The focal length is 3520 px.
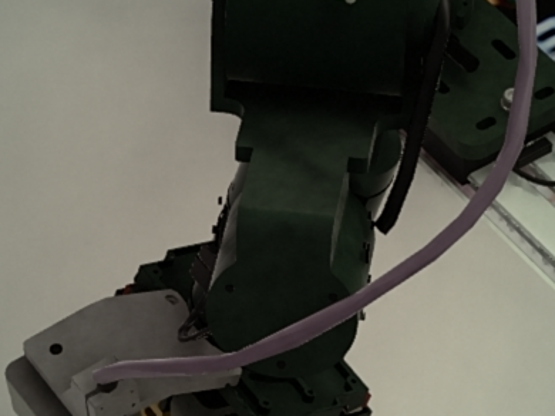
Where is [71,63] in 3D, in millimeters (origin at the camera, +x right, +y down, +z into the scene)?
(-101, -71, 1735)

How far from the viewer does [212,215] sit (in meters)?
1.66

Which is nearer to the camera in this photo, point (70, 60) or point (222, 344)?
point (222, 344)

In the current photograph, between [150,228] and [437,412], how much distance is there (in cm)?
17.4

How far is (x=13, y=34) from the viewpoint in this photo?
5.738 feet

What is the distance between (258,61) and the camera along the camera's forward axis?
1310mm

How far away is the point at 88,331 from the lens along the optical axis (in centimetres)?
138.4

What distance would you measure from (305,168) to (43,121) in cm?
43.0

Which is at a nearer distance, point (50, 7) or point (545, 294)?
point (545, 294)

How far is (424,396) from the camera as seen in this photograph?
5.197 feet

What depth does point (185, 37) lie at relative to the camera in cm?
174.7

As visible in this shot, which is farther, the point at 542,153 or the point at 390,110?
the point at 542,153

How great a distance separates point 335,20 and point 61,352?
0.599 ft

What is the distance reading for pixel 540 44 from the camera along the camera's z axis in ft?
5.74

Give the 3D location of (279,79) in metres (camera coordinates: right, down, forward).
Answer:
(0.001, -0.048, 1.319)

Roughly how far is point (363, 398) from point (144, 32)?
1.284 feet

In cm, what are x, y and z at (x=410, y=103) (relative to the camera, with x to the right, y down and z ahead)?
(5.0, -3.9, 132.3)

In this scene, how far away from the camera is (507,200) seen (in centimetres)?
167.2

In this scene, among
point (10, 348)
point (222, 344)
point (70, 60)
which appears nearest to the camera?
point (222, 344)

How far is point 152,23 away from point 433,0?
0.46 metres

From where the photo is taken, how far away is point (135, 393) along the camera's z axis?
1.34 m

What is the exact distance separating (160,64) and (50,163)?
0.08 m

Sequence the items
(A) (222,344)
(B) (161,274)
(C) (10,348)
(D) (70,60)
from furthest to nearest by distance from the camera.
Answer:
(D) (70,60) → (C) (10,348) → (B) (161,274) → (A) (222,344)
